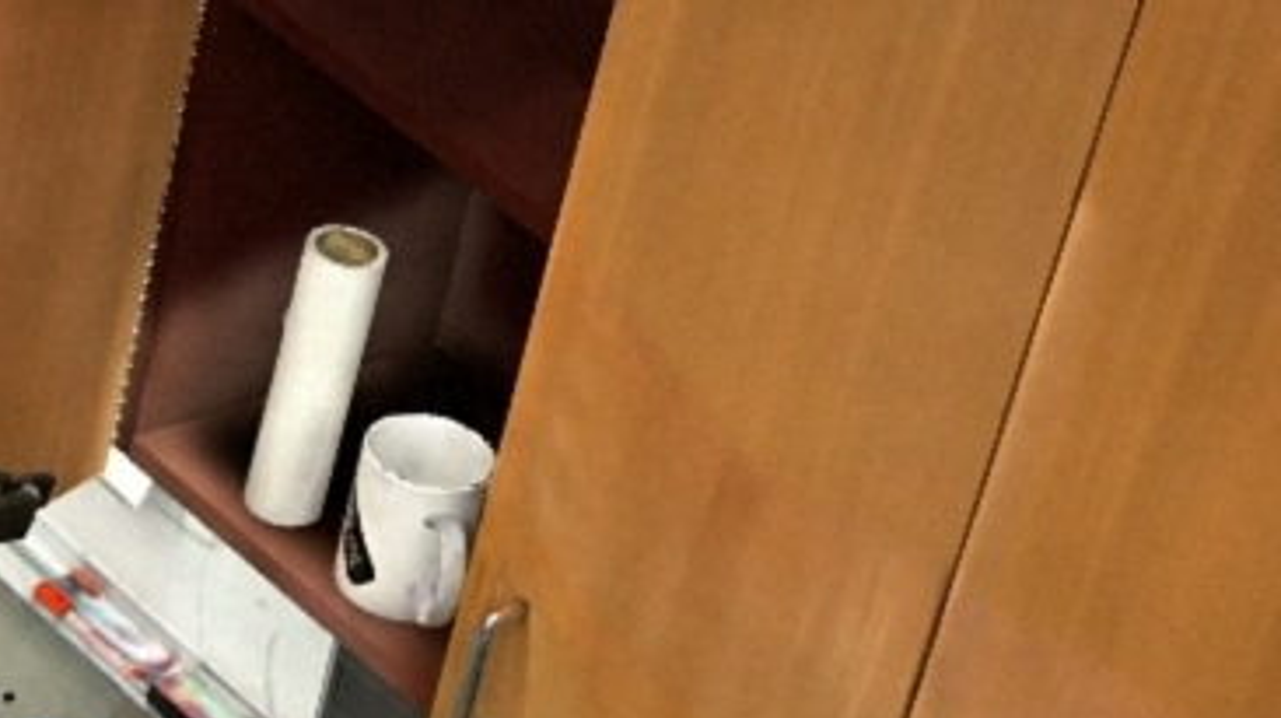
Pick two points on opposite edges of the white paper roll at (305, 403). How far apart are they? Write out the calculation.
Real size ≈ 20.9 cm
Edge pixels: (274, 525), (351, 227)
Size in the image = √((351 - 274)² + (525 - 227)²) = 308 px
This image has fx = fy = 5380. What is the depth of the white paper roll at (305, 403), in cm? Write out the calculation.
Distance = focal length · real size / size in the image = 5380 · 20.9 / 308 = 365.1 cm
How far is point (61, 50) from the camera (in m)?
3.240
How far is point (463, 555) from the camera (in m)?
3.385
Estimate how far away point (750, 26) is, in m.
2.981
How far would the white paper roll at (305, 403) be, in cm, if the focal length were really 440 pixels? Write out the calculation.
Distance = focal length · real size / size in the image = 440 · 20.9 / 308 = 29.9 cm
